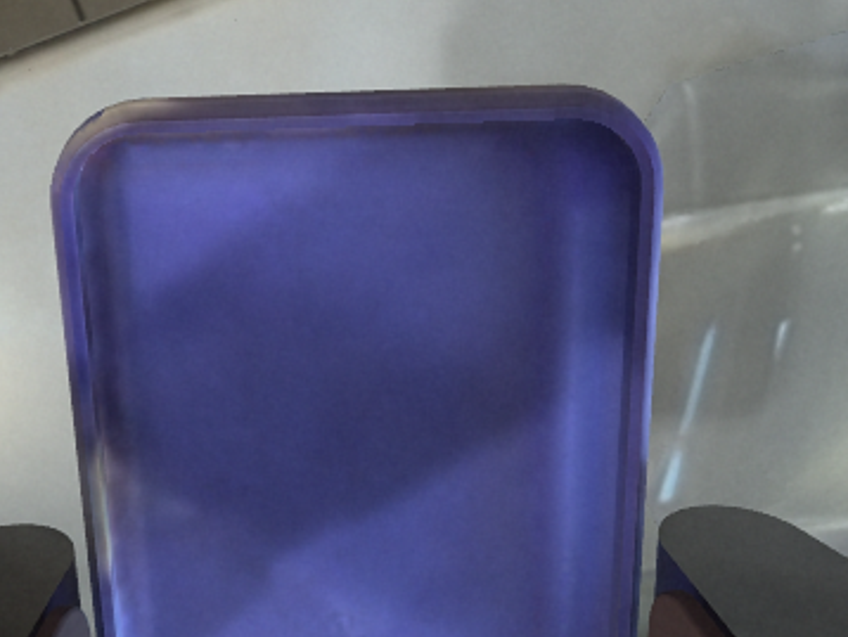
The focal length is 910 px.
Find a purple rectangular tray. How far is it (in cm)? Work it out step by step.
Position in the image: (389, 488)
Endpoints: (71, 395), (651, 395)
Apparent size = 651 - 71 = 580 px
Physical size ≈ 7.8 cm
Depth = focal length * physical size / apparent size = 910 * 7.8 / 580 = 12.2 cm
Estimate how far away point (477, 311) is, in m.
0.13
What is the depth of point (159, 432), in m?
0.13
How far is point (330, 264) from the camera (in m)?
0.12
